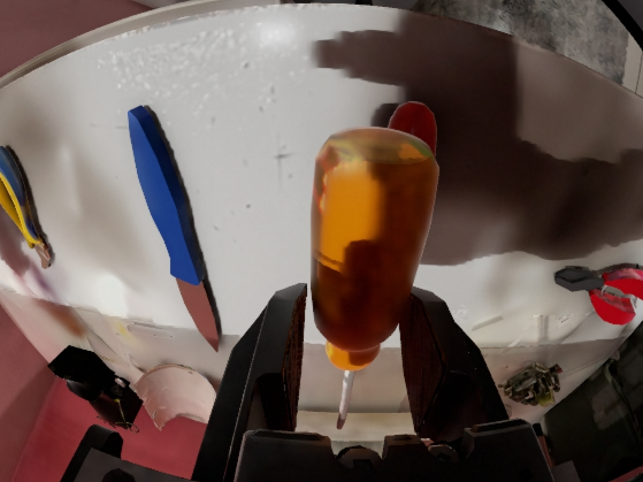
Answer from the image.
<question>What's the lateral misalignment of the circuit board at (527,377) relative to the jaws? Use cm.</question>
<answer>Right 20.5 centimetres</answer>
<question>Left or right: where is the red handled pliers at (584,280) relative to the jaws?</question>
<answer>Right</answer>
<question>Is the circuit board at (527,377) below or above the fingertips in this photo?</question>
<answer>Below</answer>
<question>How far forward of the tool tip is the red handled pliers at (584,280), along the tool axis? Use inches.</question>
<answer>1.9 inches</answer>
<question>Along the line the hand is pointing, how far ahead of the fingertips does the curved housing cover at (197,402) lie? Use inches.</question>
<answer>4.7 inches</answer>
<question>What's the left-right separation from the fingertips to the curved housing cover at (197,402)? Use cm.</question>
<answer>Left 17.3 centimetres</answer>
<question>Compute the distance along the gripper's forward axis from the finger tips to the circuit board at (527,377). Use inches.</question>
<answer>3.3 inches</answer>
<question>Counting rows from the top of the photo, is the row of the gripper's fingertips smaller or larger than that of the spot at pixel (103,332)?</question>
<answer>Smaller</answer>
